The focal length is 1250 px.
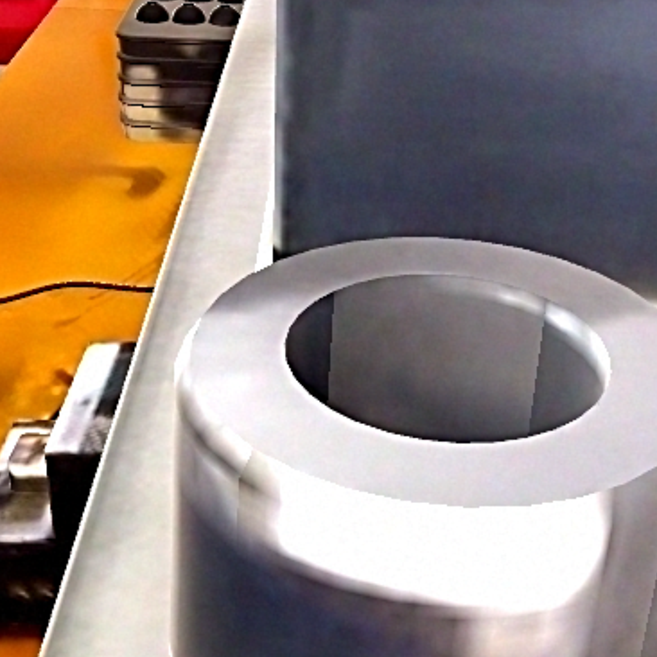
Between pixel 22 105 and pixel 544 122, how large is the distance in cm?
141.3

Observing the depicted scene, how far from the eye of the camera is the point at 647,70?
0.223 metres

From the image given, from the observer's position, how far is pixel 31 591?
0.769 m

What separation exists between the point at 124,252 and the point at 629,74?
3.386ft

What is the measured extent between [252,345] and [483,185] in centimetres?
10.0

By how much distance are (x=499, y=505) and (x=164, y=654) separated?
0.265ft

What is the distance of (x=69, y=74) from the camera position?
166.2 centimetres

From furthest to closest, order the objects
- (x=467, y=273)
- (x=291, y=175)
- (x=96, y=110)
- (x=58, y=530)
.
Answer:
1. (x=96, y=110)
2. (x=58, y=530)
3. (x=291, y=175)
4. (x=467, y=273)

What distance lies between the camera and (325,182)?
0.243m

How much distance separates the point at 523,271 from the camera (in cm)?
17.1

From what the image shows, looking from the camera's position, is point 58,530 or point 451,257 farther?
point 58,530

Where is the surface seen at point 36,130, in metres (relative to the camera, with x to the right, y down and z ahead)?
(-0.344, -0.235, 1.489)

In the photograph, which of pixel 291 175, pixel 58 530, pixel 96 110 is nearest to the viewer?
pixel 291 175

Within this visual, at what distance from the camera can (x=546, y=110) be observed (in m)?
0.229

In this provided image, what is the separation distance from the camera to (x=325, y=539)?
0.423ft

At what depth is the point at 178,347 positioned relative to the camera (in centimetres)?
26.3

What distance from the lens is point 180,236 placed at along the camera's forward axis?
30.7 centimetres

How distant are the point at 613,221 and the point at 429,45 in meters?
0.050

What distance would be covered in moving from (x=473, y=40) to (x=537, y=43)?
12mm

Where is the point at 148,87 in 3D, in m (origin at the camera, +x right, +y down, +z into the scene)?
(-0.206, -0.277, 1.432)

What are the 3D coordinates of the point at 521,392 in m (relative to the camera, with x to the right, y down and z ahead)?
(0.027, 0.009, 0.173)
